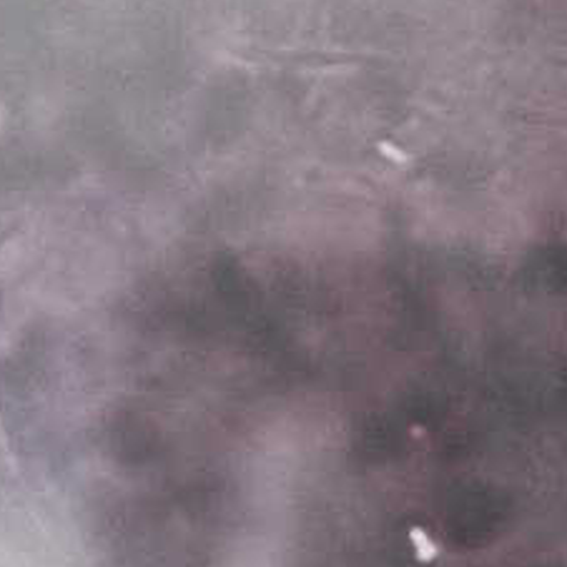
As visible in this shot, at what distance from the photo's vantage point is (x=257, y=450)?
23.6 centimetres

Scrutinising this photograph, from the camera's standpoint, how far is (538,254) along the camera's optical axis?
0.235m

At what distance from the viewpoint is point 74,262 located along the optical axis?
24.1cm

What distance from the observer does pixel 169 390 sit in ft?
0.780

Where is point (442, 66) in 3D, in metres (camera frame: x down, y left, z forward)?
(-0.036, -0.027, 0.240)

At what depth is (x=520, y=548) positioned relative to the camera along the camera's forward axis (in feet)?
0.759

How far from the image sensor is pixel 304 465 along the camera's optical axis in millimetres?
235

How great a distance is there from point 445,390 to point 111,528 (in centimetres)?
6.0

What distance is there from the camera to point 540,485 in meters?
0.232

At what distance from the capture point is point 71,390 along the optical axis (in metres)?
0.238

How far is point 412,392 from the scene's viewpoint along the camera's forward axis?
9.24 inches

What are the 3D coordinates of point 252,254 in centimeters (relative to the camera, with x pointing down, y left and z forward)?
(-0.5, 0.5, 24.0)

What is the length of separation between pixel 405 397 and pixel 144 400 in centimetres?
4.4

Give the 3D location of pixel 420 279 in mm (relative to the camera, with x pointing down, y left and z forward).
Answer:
(-1, -23, 237)
